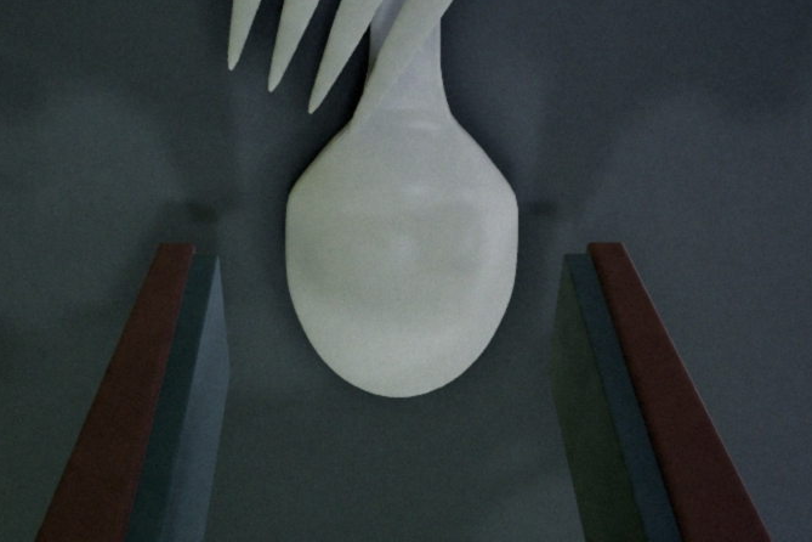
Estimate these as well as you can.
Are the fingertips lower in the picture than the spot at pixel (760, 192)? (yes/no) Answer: Yes.
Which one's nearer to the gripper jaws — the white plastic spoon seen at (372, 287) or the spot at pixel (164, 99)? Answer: Pretty sure it's the white plastic spoon seen at (372, 287).
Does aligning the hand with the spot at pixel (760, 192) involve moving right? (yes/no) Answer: yes
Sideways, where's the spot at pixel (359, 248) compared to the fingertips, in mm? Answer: Roughly 4 mm left for the spot at pixel (359, 248).
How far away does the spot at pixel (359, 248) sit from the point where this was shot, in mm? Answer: 136 mm or so.
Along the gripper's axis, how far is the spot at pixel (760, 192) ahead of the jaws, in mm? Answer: Roughly 24 mm.
